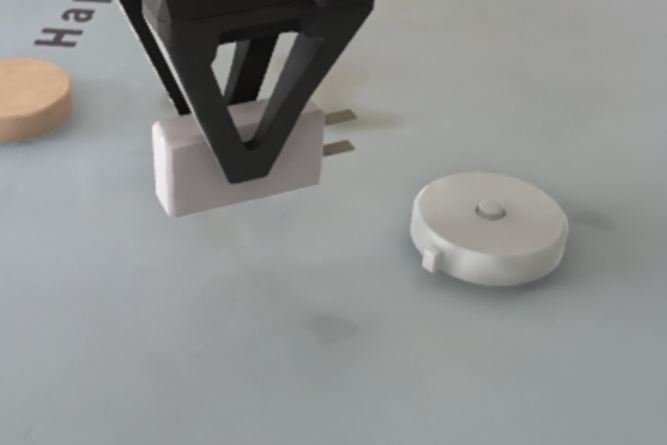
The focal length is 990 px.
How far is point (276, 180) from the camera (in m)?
0.347
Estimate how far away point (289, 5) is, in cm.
28.4
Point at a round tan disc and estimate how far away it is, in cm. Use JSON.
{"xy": [5, 108], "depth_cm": 44.8}
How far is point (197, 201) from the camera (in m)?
0.340
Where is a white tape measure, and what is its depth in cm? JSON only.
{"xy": [536, 254], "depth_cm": 35.5}
